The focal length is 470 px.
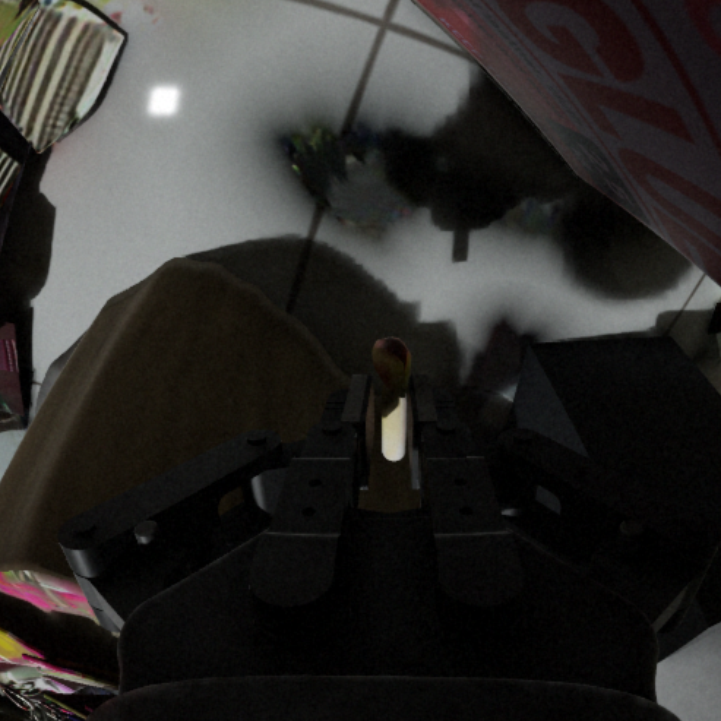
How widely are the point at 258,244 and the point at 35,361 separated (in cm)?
21.1

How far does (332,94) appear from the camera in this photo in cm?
21.8

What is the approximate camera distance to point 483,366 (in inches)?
13.66

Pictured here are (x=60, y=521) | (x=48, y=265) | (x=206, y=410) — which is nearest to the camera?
(x=60, y=521)

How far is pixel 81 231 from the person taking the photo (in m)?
0.252

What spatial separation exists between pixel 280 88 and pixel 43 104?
5.26 inches

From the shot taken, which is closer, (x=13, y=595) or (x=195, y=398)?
(x=13, y=595)

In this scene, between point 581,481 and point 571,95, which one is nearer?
point 581,481

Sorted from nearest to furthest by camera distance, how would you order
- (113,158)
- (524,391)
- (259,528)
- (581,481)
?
(581,481)
(259,528)
(113,158)
(524,391)

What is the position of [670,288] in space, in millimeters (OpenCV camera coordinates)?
(245, -53, 316)

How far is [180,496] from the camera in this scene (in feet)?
0.297

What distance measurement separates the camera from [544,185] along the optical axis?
258 mm

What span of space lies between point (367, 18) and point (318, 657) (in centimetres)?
25.2

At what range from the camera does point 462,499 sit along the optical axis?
81 mm

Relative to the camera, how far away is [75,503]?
0.457ft

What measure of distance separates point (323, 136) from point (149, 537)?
218mm

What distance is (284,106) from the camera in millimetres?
220

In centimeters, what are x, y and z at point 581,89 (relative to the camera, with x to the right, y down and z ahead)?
(6.9, -8.4, 11.9)

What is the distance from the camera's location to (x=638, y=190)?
157mm

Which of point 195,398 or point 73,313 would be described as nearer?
point 195,398

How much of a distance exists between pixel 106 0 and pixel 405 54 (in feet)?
0.541

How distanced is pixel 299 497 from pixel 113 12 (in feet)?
0.827

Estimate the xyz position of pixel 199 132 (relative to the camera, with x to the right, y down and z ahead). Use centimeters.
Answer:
(-8.9, -12.1, 22.4)
